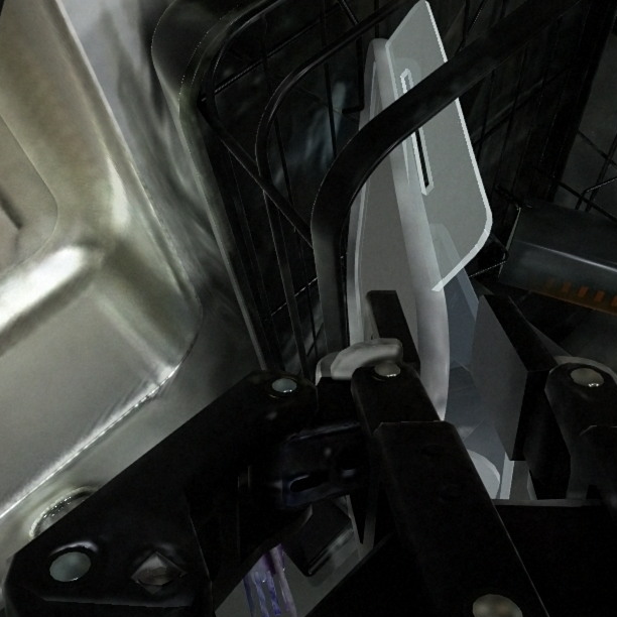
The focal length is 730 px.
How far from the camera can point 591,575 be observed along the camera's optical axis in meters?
0.088

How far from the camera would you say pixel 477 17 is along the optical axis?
0.388 metres

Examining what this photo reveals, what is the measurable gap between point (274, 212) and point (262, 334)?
0.455 feet

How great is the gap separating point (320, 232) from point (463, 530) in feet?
0.391

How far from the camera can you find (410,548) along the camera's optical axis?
0.085m

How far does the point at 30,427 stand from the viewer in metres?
0.438

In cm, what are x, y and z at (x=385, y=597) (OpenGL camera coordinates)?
(0.9, -3.3, -8.4)

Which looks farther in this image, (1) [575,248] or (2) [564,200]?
(2) [564,200]

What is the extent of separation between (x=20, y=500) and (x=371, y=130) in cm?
33.2

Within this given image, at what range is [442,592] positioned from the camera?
0.250 feet

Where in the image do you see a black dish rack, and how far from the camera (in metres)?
(349, 162), 0.181 metres

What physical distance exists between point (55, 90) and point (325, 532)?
299mm

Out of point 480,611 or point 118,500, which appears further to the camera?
point 118,500

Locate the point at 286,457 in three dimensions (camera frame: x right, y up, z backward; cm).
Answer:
(-0.4, -2.4, -12.0)

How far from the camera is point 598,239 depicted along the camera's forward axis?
0.475m

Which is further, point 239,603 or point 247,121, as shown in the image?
point 239,603

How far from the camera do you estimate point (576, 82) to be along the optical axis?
485mm

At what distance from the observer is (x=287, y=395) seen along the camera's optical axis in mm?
119
